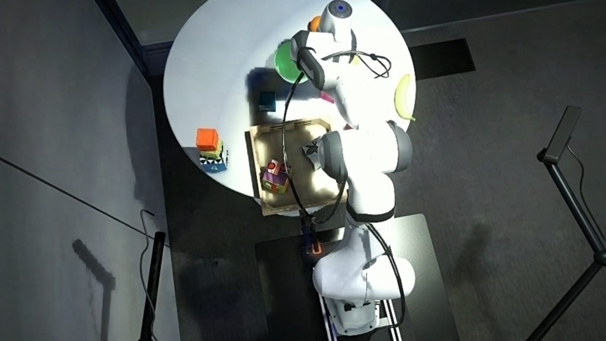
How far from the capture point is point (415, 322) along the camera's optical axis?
1508 mm

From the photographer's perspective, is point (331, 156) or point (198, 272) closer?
point (331, 156)

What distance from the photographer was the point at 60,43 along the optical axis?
1561mm

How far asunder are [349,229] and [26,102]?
3.092ft

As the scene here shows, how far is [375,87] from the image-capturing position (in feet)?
3.49

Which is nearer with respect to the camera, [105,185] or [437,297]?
[437,297]

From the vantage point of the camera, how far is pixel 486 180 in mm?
2697

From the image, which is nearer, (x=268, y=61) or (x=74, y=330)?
(x=74, y=330)

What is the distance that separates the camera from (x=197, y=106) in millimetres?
1643

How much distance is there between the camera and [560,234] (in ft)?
8.57

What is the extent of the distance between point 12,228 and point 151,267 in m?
0.33

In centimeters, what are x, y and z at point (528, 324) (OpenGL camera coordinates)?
(120.9, -82.6, -246.5)

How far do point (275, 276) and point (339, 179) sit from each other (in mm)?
635

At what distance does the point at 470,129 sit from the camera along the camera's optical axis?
278.9 cm

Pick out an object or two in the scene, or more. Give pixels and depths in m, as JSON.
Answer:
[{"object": "yellow banana", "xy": [400, 105], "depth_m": 1.620}, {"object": "patterned block", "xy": [209, 165], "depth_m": 1.509}, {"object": "orange block", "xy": [205, 135], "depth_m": 1.412}]

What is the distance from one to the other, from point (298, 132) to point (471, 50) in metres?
1.84

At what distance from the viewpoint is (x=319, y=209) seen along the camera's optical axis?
2621 millimetres

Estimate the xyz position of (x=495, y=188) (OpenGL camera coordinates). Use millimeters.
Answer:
(1123, -105, -2684)
